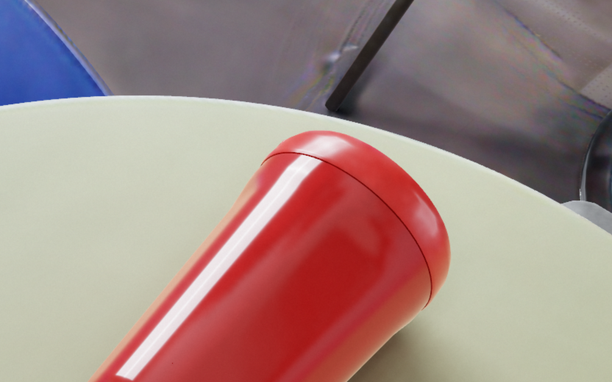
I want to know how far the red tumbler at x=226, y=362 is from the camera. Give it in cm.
47.5 cm
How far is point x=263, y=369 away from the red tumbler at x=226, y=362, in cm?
1.4 cm
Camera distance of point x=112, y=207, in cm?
61.5 cm
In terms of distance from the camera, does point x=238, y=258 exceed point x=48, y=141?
no
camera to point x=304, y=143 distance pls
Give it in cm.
52.6 cm
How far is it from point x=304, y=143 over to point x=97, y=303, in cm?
12.1 cm
